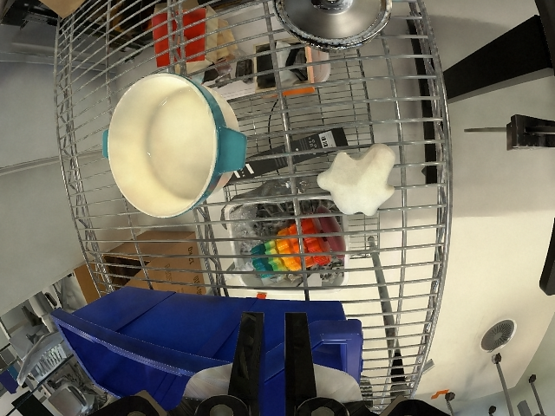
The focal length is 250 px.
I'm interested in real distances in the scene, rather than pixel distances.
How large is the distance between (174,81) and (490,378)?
6.792 ft

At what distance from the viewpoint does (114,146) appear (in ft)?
0.684

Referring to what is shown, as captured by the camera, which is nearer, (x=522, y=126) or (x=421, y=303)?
(x=522, y=126)

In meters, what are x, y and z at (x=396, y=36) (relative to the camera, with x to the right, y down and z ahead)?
(0.107, -0.153, 0.173)

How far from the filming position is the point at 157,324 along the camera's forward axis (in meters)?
0.221

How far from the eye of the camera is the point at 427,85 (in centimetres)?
65.4

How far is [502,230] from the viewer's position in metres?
0.781

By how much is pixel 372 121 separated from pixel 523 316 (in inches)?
61.50

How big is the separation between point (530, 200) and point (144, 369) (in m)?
1.389

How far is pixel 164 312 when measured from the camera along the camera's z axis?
247mm

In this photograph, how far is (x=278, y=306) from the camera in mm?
251

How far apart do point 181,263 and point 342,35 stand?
105.8 centimetres

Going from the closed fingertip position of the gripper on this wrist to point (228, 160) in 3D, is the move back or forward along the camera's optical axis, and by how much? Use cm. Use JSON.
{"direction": "forward", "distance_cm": 9.8}

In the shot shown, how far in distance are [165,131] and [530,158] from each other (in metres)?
1.263

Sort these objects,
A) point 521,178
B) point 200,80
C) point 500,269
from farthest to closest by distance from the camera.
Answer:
point 500,269
point 521,178
point 200,80

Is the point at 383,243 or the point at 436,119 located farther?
the point at 383,243

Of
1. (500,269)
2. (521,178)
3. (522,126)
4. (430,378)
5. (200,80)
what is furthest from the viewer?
(430,378)

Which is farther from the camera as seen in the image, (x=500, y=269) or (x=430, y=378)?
(x=430, y=378)

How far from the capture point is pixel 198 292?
115.2 centimetres

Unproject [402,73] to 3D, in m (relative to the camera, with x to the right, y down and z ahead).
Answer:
(0.454, -0.489, 0.749)

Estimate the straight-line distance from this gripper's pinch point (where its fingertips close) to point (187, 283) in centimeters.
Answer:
24.7

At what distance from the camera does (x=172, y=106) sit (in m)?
0.237

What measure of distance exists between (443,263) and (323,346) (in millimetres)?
169

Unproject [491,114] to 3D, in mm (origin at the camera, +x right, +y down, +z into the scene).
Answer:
(829, -362, 687)

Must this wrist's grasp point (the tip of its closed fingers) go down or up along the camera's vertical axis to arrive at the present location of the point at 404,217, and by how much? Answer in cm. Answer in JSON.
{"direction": "up", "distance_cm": 3.8}

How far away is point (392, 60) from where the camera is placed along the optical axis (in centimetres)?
74.5

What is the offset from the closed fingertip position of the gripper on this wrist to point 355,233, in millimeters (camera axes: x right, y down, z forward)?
(75, -22, 144)
